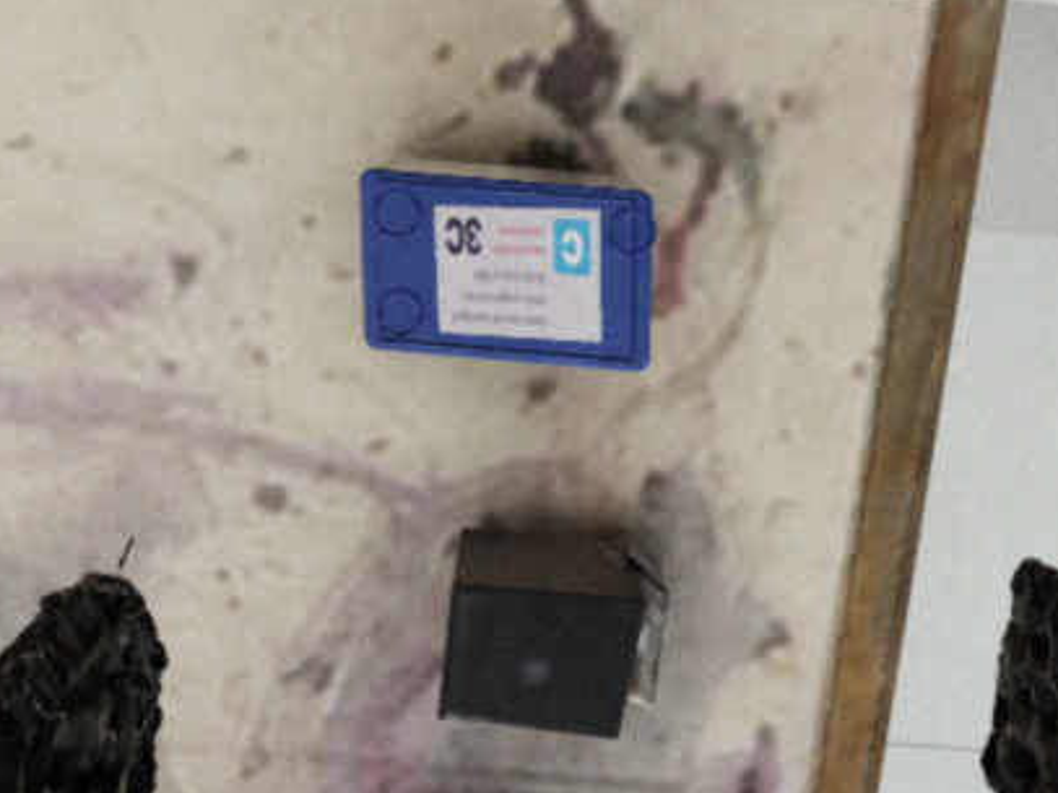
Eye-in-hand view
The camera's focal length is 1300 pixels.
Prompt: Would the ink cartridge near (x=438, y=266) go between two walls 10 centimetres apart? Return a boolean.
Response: true

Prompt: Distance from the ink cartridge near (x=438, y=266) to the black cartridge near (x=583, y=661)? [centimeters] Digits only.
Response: 7.3

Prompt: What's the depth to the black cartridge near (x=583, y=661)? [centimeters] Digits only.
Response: 21.7

